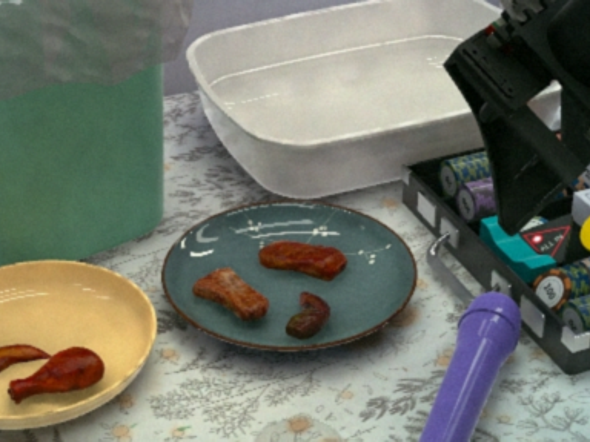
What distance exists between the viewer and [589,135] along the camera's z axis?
709mm

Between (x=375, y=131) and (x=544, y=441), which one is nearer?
(x=544, y=441)

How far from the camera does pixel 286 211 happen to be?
1118mm

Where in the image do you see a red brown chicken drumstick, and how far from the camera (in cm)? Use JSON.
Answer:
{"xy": [77, 367], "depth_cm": 92.1}

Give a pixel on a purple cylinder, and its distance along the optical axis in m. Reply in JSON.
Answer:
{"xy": [501, 315], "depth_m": 0.952}

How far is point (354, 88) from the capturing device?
4.481ft

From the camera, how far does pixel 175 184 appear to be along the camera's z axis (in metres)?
1.20

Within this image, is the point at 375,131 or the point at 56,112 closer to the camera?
the point at 56,112

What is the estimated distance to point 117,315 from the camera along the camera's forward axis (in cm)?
101.3

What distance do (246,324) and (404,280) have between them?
0.14 m

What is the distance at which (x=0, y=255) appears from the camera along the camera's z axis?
106.2 cm

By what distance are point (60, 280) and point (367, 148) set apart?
309mm

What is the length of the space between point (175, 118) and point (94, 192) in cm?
27.9

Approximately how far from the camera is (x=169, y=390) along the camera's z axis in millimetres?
945

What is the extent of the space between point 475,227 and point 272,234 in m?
0.18

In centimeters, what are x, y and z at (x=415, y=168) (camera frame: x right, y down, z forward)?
(11.4, -5.0, 115.7)

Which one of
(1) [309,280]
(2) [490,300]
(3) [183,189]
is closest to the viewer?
(2) [490,300]

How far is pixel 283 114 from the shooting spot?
131.7 cm

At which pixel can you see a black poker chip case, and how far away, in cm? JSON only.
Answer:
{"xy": [446, 224], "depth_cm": 108.3}

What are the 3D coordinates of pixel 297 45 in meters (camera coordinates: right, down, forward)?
(0.003, -0.195, 1.352)
